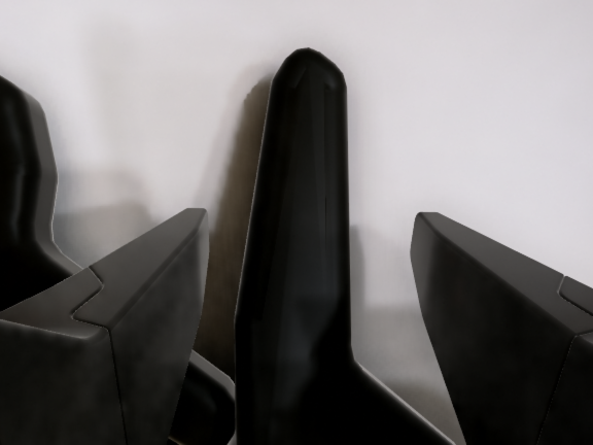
| point 221,260 depth beyond the black spring clamp @ 284,349 | 3.1 centimetres |
| point 174,230 camera distance | 9.3 centimetres |
| point 481,345 depth estimate | 8.2 centimetres |
| depth at point 189,4 | 13.8 centimetres |
| Distance (the black spring clamp @ 284,349, point 174,230) | 3.2 centimetres |
| est. distance point 517,368 to point 218,70 | 9.9 centimetres |
| deeper object, point 517,368 vs point 218,70 | point 218,70 |
| camera range to point 459,383 | 9.0 centimetres |
